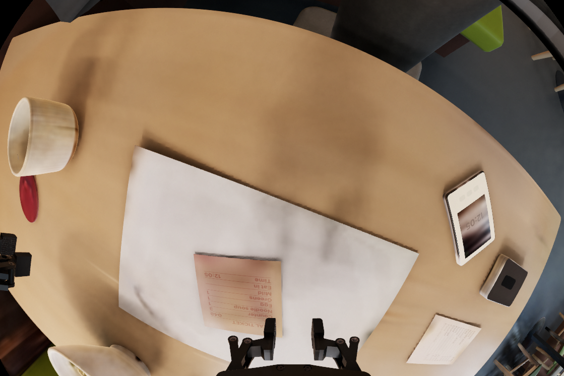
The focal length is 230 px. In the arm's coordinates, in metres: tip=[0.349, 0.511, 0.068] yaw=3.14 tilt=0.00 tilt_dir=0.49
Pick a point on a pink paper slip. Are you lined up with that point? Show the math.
Pink paper slip: at (226, 302)
Spot straight below the gripper: (293, 300)
Error right in the image ~ -0.066 m
Error up in the image ~ -0.004 m
Image right, in the arm's axes = (cos(yaw), sin(yaw)) = (cos(3.14), sin(3.14)) = (-1.000, 0.002)
Image up, in the arm's axes = (-sin(yaw), cos(yaw)) = (-0.002, -1.000)
Move = error right * image right + error up * image up = -0.066 * (-1.000, 0.002) + (-0.004) * (-0.002, -1.000) = (0.066, 0.004) m
New position = tip + move = (0.349, 0.511) + (0.066, 0.004) = (0.415, 0.515) m
Distance to move = sqrt(0.066**2 + 0.004**2) = 0.066 m
Lined up (within 0.02 m)? 0.066 >= 0.02, so no
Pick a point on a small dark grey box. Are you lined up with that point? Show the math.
Small dark grey box: at (507, 274)
Spot straight below the gripper: (293, 300)
Error right in the image ~ 0.275 m
Error up in the image ~ 0.007 m
Image right, in the arm's axes = (cos(yaw), sin(yaw)) = (cos(3.14), sin(3.14)) = (-1.000, 0.002)
Image up, in the arm's axes = (-sin(yaw), cos(yaw)) = (-0.002, -1.000)
Move = error right * image right + error up * image up = 0.275 * (-1.000, 0.002) + 0.007 * (-0.002, -1.000) = (-0.275, -0.006) m
New position = tip + move = (0.349, 0.511) + (-0.275, -0.006) = (0.074, 0.505) m
Distance to move = sqrt((-0.275)**2 + (-0.006)**2) = 0.275 m
Lined up (within 0.02 m)? 0.275 >= 0.02, so no
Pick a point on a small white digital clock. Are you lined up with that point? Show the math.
Small white digital clock: at (473, 220)
Spot straight below the gripper: (293, 300)
Error right in the image ~ 0.188 m
Error up in the image ~ 0.080 m
Image right, in the arm's axes = (cos(yaw), sin(yaw)) = (cos(3.14), sin(3.14)) = (-1.000, 0.002)
Image up, in the arm's axes = (-sin(yaw), cos(yaw)) = (-0.002, -1.000)
Move = error right * image right + error up * image up = 0.188 * (-1.000, 0.002) + 0.080 * (-0.002, -1.000) = (-0.188, -0.080) m
New position = tip + move = (0.349, 0.511) + (-0.188, -0.080) = (0.161, 0.431) m
Distance to move = sqrt((-0.188)**2 + (-0.080)**2) = 0.204 m
Lined up (within 0.02 m)? 0.204 >= 0.02, so no
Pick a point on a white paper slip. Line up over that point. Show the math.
White paper slip: at (452, 338)
Spot straight below the gripper: (293, 300)
Error right in the image ~ 0.224 m
Error up in the image ~ -0.093 m
Image right, in the arm's axes = (cos(yaw), sin(yaw)) = (cos(3.14), sin(3.14)) = (-1.000, 0.002)
Image up, in the arm's axes = (-sin(yaw), cos(yaw)) = (-0.002, -1.000)
Move = error right * image right + error up * image up = 0.224 * (-1.000, 0.002) + (-0.093) * (-0.002, -1.000) = (-0.224, 0.093) m
New position = tip + move = (0.349, 0.511) + (-0.224, 0.093) = (0.125, 0.604) m
Distance to move = sqrt((-0.224)**2 + 0.093**2) = 0.243 m
Lined up already (within 0.02 m)? 0.243 >= 0.02, so no
